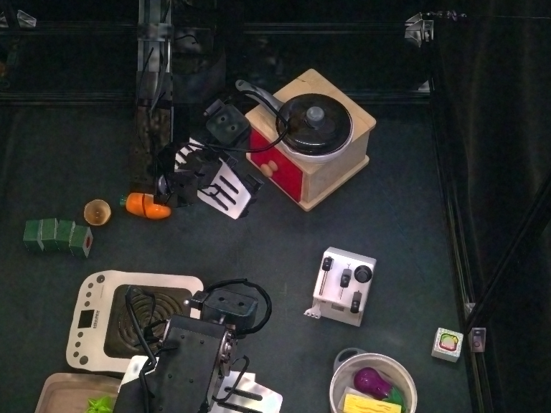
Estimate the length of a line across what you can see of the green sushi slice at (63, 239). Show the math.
Real size ≈ 5.0 cm
Edges: (62, 251), (66, 220)
Size in the image = √((66 − 62)² + (251 − 220)²) = 31 px
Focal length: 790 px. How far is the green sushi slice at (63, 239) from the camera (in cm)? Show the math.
Depth = focal length × real size / size in the image = 790 × 5.0 / 31 = 127.4 cm
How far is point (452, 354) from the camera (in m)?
1.12
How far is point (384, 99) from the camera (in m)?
1.37
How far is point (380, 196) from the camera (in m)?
1.28
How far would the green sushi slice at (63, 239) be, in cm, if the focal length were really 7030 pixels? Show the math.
Depth = focal length × real size / size in the image = 7030 × 5.0 / 31 = 1133.9 cm
